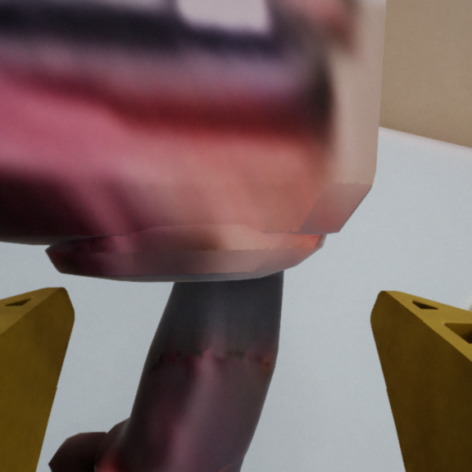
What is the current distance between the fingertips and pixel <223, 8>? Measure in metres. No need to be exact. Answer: 0.07 m
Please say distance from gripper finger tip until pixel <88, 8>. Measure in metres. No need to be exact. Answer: 0.08 m
